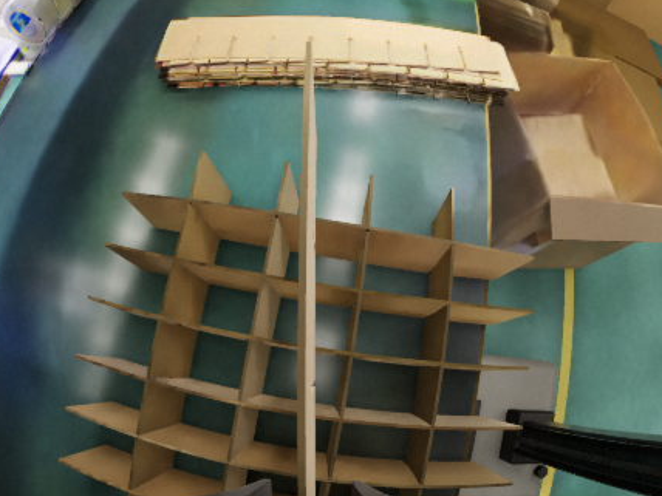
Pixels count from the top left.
In camera coordinates, the long strip at pixel (410, 56) has a depth of 19.1 inches.
In the depth comparison of the brown slotted strip at pixel (305, 485) and the spot at pixel (257, 322), the closer one is the brown slotted strip at pixel (305, 485).
Seen from the camera, the spot at pixel (591, 209) lies at a depth of 29.1 inches.
From the spot at pixel (529, 455) to the long strip at pixel (410, 56) it is 37.3 inches.
Measured from the camera, the spot at pixel (3, 71) is 19.4 inches away.
Checking the spot at pixel (156, 113) against the spot at pixel (144, 298), the one with less depth is the spot at pixel (144, 298).
A string stretched from the brown slotted strip at pixel (305, 485) to the spot at pixel (174, 223) would measure 14.0 inches.
The direct distance between the spot at pixel (257, 322) and the spot at pixel (591, 209) works out to 31.4 inches.
